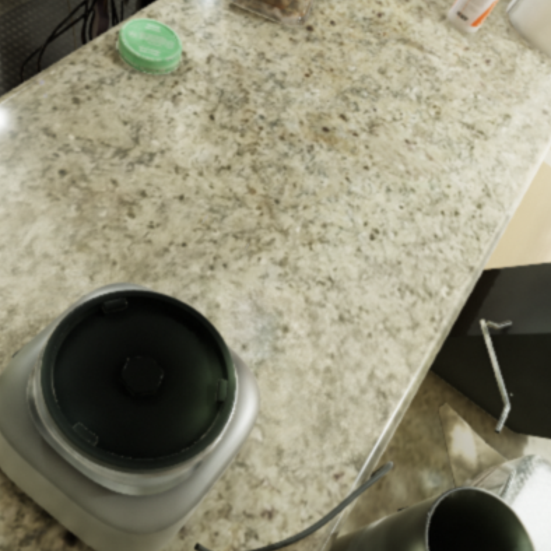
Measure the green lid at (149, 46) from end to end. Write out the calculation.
True size: about 7.2 cm
Opposite edges: (116, 46), (181, 46)
Size in the image = 181 - 116 = 65 px
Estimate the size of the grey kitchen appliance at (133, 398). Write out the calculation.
True size: about 16.9 cm
Opposite edges: (42, 506), (203, 316)
Size in the image = sqrt((203 - 42)^2 + (506 - 316)^2) = 249 px
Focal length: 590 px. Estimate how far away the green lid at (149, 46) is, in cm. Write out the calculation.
Distance from the camera = focal length * true size / size in the image = 590 * 7.2 / 65 = 65.4 cm
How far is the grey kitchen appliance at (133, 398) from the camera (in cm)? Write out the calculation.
Distance from the camera = focal length * true size / size in the image = 590 * 16.9 / 249 = 40.0 cm
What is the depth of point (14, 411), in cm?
37.0
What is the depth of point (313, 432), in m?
0.517
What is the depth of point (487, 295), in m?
0.684
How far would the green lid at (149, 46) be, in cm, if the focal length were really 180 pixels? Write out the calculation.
Distance from the camera = focal length * true size / size in the image = 180 * 7.2 / 65 = 19.9 cm
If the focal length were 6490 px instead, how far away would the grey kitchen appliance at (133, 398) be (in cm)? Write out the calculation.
Distance from the camera = focal length * true size / size in the image = 6490 * 16.9 / 249 = 440.5 cm
